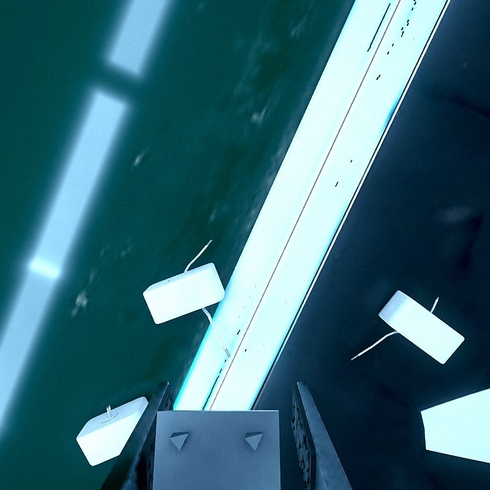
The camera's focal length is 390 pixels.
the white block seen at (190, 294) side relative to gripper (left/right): Left
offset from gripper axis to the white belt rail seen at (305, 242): Right 4 cm / up 8 cm
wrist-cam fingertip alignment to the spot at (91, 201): Left 8 cm / up 10 cm
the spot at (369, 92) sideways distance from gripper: Right 7 cm
